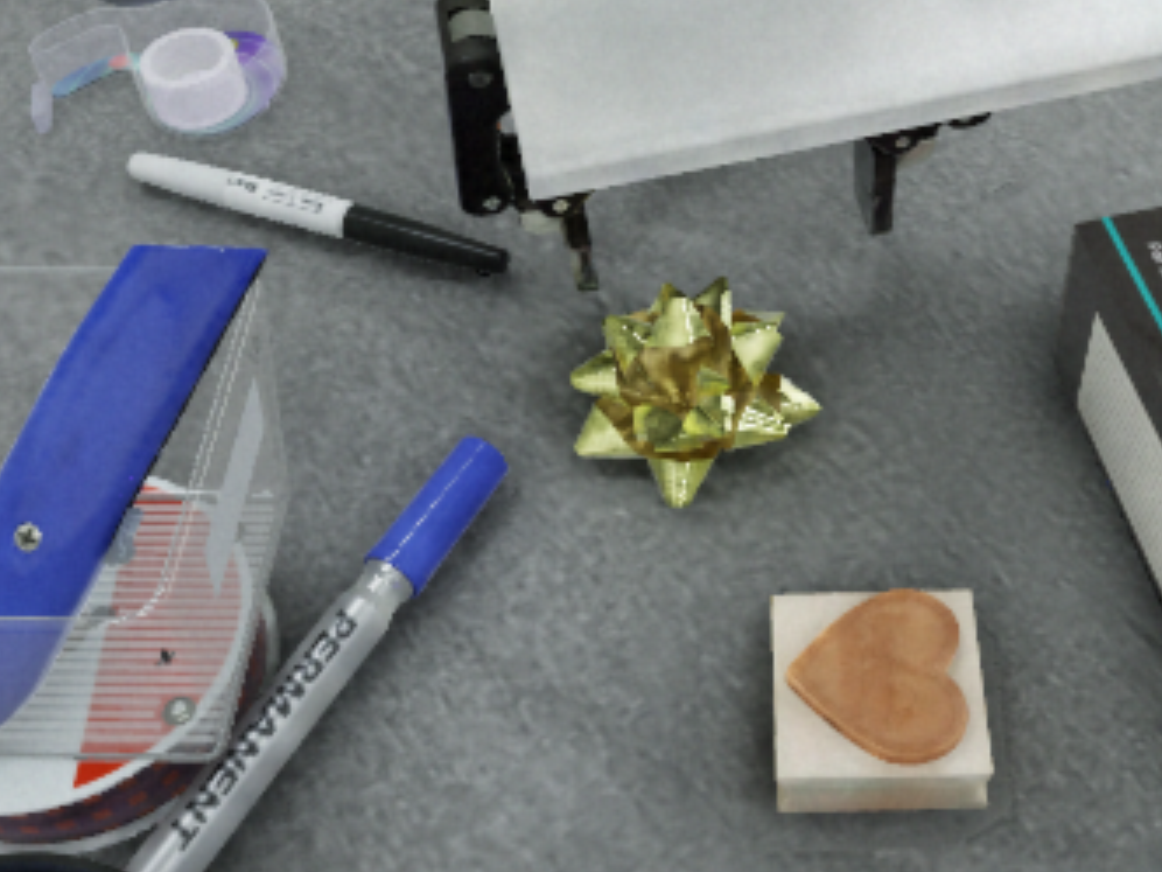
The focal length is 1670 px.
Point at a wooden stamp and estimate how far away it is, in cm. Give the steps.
Position in the image: (918, 723)
Endpoints: (879, 592), (885, 808)
Size in the image = √((885 - 879)² + (808 - 592)²) = 216 px
Actual size ≈ 5.2 cm
Depth = focal length · actual size / size in the image = 1670 · 5.2 / 216 = 40.2 cm
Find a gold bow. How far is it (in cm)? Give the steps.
Position in the image: (680, 418)
Endpoints: (583, 455), (783, 316)
Size in the image = √((783 - 583)² + (455 - 316)²) = 244 px
Actual size ≈ 7.3 cm
Depth = focal length · actual size / size in the image = 1670 · 7.3 / 244 = 50.0 cm
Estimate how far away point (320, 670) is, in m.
0.419
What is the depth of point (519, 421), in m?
0.488
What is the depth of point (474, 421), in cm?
48.9
